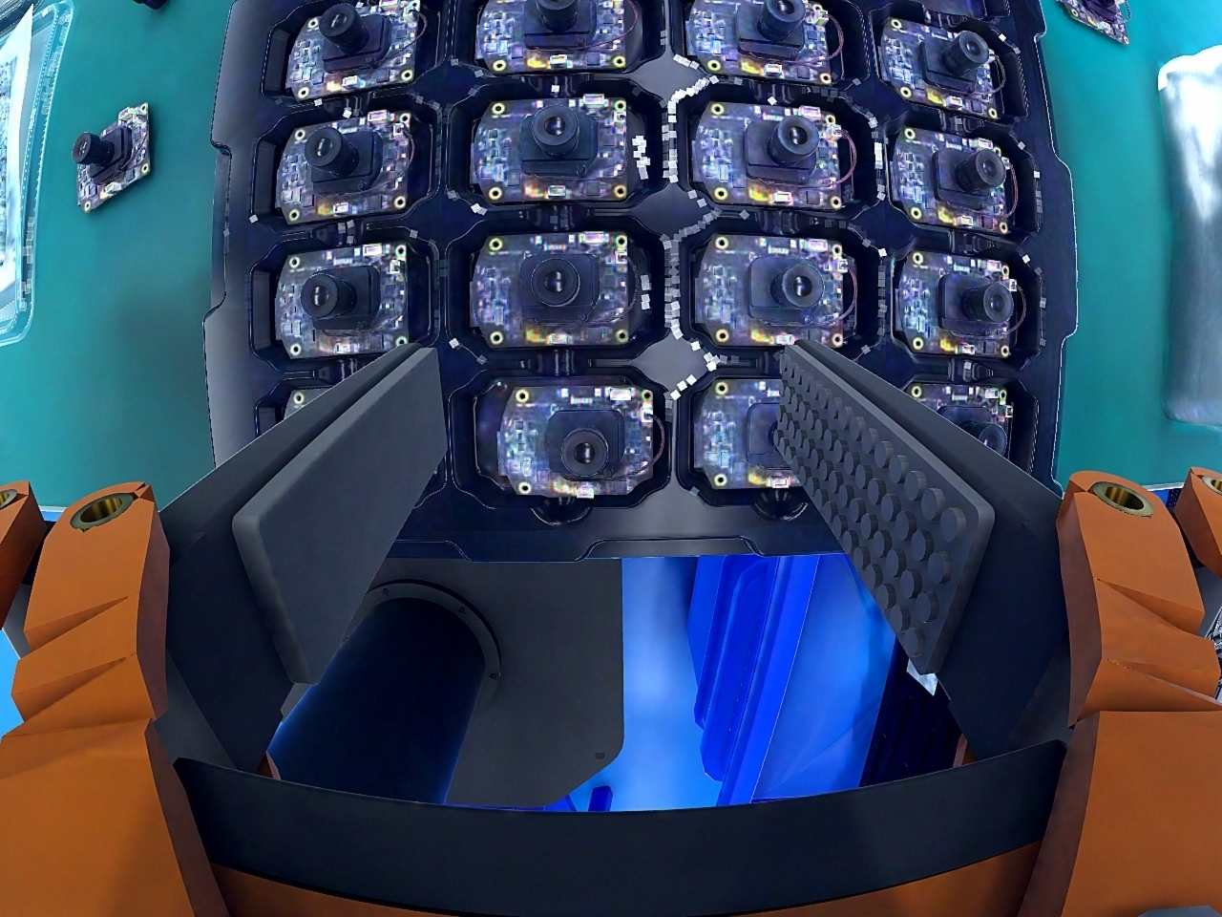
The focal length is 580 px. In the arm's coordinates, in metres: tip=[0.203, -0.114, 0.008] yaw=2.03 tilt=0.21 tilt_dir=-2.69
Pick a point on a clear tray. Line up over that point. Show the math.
Clear tray: pixel (17, 282)
Going straight down, the gripper lands at: (606, 363)
Offset right in the image ≈ -0.305 m
Offset up in the image ≈ 0.063 m
Image right, in the arm's axes = (cos(yaw), sin(yaw)) = (cos(2.03), sin(2.03)) = (-0.443, 0.896)
Image up, in the arm's axes = (-sin(yaw), cos(yaw)) = (-0.896, -0.443)
Move = offset right × image right + offset up × image up = -0.305 × (-0.443, 0.896) + 0.063 × (-0.896, -0.443) = (0.079, -0.301) m
New position = tip + move = (0.203, -0.114) + (0.079, -0.301) = (0.282, -0.415) m
Distance to move = √(0.079² + (-0.301)²) = 0.311 m
Lined up to begin with (within 0.02 m)? 0.311 ≥ 0.02, so no
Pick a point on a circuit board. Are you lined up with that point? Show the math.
Circuit board: pixel (931, 309)
Going straight down, the gripper lands at: (606, 363)
Offset right in the image ≈ 0.124 m
Offset up in the image ≈ 0.023 m
Image right, in the arm's axes = (cos(yaw), sin(yaw)) = (cos(2.03), sin(2.03)) = (-0.443, 0.896)
Image up, in the arm's axes = (-sin(yaw), cos(yaw)) = (-0.896, -0.443)
Move = offset right × image right + offset up × image up = 0.124 × (-0.443, 0.896) + 0.023 × (-0.896, -0.443) = (-0.076, 0.101) m
New position = tip + move = (0.203, -0.114) + (-0.076, 0.101) = (0.127, -0.013) m
Distance to move = √((-0.076)² + 0.101²) = 0.126 m
Lined up (within 0.02 m)? 0.126 ≥ 0.02, so no
